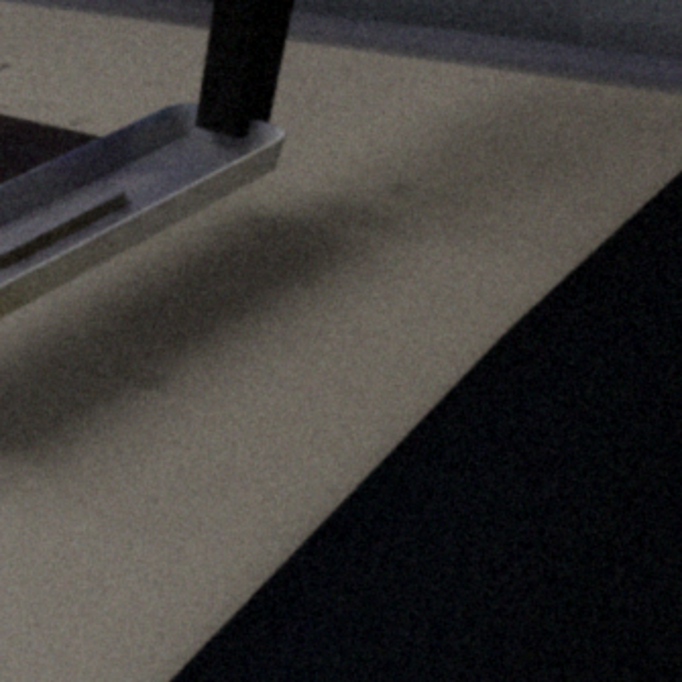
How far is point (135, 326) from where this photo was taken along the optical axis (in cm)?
61.0

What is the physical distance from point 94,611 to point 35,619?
0.021 metres

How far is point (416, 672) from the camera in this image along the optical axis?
1.322 feet

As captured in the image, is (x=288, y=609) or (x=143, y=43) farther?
(x=143, y=43)

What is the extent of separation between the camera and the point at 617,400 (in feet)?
1.651

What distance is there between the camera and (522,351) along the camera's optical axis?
53.6cm

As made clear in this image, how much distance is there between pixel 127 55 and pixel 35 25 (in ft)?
0.399

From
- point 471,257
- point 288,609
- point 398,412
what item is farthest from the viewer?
point 471,257

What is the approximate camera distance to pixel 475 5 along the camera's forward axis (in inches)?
78.36

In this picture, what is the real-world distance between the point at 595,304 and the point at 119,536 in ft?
0.713

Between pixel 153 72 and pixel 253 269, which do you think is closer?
pixel 253 269

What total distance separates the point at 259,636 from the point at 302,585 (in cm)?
2.5

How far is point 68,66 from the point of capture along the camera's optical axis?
2.977 feet

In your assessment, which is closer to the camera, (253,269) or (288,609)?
(288,609)

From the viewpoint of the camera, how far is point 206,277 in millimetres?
641

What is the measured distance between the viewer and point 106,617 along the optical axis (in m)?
0.455

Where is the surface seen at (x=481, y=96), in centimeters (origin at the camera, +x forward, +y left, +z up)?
(78.5, -8.3, 14.4)

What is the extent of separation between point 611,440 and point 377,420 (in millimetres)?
95

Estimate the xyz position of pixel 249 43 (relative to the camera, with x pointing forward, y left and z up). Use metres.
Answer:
(0.615, 0.043, 0.139)

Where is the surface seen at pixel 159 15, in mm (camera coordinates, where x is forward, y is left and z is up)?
(976, 135, 243)

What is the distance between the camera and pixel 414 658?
1.338 feet

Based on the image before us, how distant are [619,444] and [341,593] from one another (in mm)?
118

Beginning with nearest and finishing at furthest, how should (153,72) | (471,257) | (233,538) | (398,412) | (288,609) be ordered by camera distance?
(288,609), (233,538), (398,412), (471,257), (153,72)
